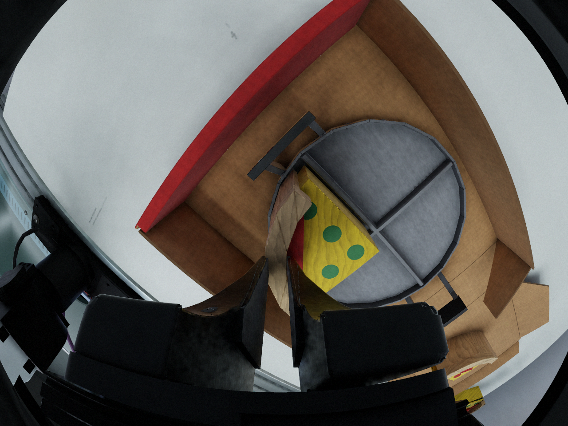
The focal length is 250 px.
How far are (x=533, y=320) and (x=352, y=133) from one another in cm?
42.3

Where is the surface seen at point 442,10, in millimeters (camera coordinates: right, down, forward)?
(124, -159, 118)

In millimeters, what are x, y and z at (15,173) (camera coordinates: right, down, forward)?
(-393, -58, 203)

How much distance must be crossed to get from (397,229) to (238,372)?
0.16 metres

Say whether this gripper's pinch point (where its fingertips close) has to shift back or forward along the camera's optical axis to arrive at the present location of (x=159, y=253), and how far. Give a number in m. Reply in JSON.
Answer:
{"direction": "forward", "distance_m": 0.080}

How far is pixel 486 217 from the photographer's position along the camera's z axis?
18.0cm

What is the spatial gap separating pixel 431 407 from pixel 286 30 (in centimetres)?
19.5

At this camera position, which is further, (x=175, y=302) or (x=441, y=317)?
(x=175, y=302)

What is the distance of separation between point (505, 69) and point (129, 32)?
1.066 feet

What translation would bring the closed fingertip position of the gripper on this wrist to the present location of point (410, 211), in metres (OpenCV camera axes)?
(0.106, -0.026, 0.039)

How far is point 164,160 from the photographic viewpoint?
0.603 ft

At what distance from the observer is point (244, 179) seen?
7.21 inches

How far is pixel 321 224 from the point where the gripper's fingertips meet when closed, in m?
0.03

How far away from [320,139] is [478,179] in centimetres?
13.2

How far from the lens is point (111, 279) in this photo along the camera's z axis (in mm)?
231

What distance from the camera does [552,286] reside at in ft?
0.70

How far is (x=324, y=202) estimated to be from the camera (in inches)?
5.61

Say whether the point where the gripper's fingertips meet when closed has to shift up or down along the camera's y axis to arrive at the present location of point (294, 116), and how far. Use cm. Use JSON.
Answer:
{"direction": "up", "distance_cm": 9.1}

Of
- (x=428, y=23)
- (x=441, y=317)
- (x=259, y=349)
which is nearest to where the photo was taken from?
(x=259, y=349)

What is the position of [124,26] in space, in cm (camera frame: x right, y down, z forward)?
(-13.6, -15.9, 13.7)

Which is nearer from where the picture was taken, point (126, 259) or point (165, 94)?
point (165, 94)

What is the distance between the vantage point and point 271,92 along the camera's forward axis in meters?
0.13

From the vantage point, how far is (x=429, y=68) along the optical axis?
10.7 cm

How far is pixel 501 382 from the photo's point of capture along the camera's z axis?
13.24 inches

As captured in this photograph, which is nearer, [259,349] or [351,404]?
[351,404]

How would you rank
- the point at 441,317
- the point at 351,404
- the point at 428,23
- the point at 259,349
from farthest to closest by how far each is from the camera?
1. the point at 441,317
2. the point at 428,23
3. the point at 259,349
4. the point at 351,404

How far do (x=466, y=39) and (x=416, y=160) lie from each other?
11.8 cm
